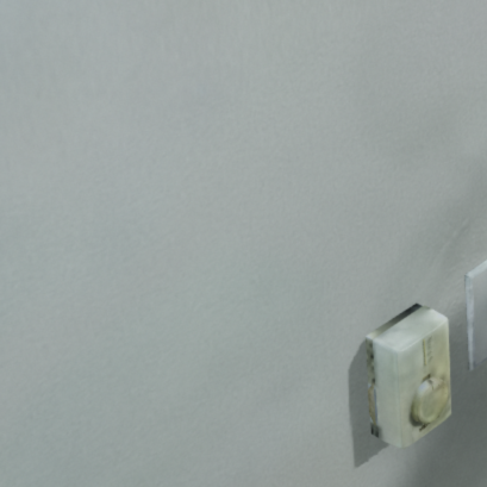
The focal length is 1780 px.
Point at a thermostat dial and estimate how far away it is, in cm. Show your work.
Location: (424, 397)
Endpoints: (419, 422), (440, 379)
Apparent size = sqrt((440 - 419)^2 + (422 - 379)^2) = 48 px
Actual size ≈ 4.4 cm
Depth = focal length * actual size / apparent size = 1780 * 4.4 / 48 = 163.2 cm
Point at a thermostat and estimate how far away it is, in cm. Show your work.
Location: (413, 336)
Endpoints: (406, 309), (411, 444)
Apparent size = sqrt((411 - 406)^2 + (444 - 309)^2) = 135 px
Actual size ≈ 12.5 cm
Depth = focal length * actual size / apparent size = 1780 * 12.5 / 135 = 164.8 cm
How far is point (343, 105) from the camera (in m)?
1.47
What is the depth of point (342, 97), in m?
1.46
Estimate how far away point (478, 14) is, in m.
1.56
